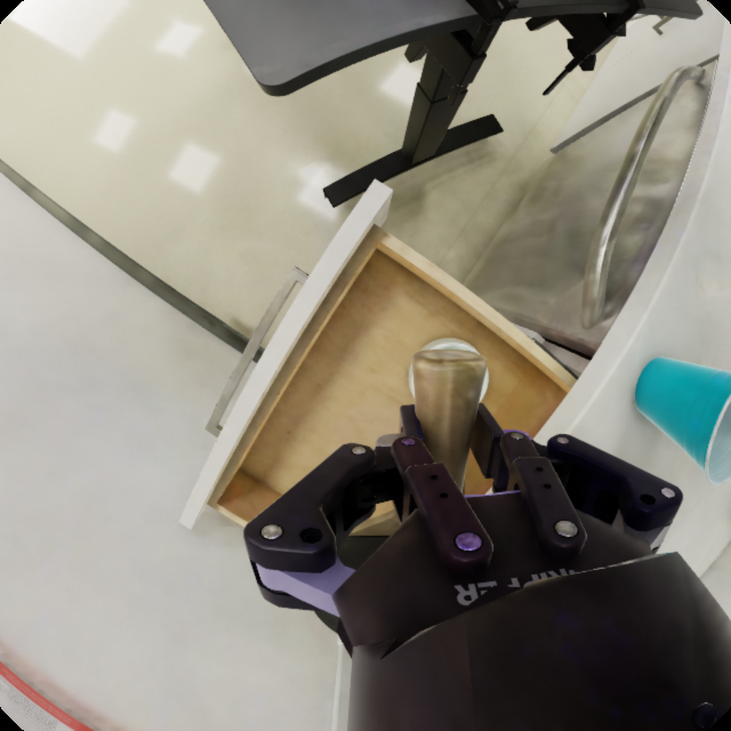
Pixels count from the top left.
the spot at pixel <197, 175> depth (meters) = 0.992
the spot at pixel <516, 376> observed depth (meters) = 0.432
the spot at pixel <16, 290> depth from viewpoint (meters) = 0.488
